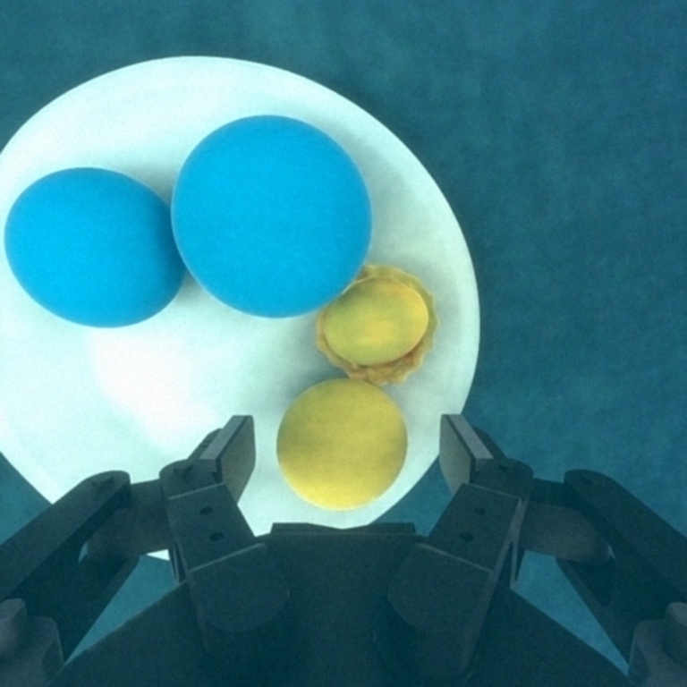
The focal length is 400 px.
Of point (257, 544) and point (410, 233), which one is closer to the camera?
point (257, 544)

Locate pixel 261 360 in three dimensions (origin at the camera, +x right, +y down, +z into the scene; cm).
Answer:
(-3.5, 0.7, 17.1)

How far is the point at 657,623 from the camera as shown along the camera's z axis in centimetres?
6.9

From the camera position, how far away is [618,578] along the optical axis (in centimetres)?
8.1

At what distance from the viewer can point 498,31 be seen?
0.153 metres

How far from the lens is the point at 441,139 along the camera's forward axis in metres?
0.160

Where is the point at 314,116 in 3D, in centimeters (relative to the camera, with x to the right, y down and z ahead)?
(-1.0, -7.9, 13.8)

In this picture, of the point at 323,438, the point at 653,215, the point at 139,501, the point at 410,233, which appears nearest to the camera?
the point at 139,501

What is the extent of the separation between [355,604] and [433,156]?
0.513 ft

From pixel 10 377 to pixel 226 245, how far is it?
11.2 centimetres

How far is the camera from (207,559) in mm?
68

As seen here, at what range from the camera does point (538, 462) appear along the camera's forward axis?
0.662 feet

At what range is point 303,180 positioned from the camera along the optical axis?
4.00 inches

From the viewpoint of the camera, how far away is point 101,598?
0.091m

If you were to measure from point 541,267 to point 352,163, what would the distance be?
0.348 feet

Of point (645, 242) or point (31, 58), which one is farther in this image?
point (645, 242)

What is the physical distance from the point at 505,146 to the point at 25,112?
181 millimetres

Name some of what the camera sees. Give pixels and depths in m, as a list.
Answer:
- small blue ball (101,258): 0.109 m
- yellow ball (357,462): 0.132 m
- large blue ball (233,224): 0.101 m
